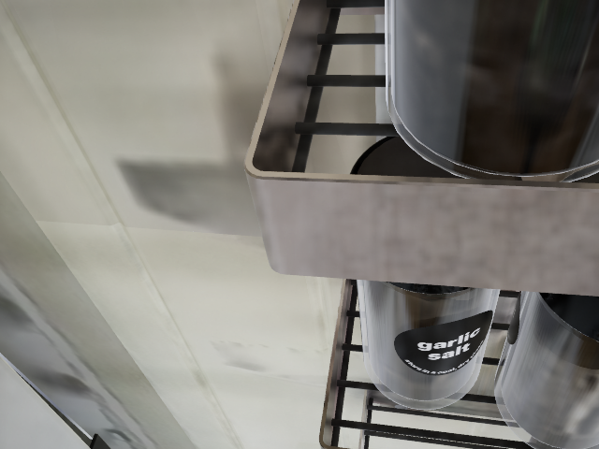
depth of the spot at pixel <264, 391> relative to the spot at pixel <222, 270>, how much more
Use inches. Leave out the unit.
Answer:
4.1
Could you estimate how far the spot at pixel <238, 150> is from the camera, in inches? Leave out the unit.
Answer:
8.1
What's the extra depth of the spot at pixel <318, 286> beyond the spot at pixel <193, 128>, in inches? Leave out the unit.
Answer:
2.7
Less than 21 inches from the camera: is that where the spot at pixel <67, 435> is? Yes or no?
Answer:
yes
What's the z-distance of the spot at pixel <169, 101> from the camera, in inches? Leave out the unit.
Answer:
7.6
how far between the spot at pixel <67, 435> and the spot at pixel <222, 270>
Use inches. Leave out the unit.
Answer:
3.9
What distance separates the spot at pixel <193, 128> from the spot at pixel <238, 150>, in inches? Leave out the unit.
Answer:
0.6
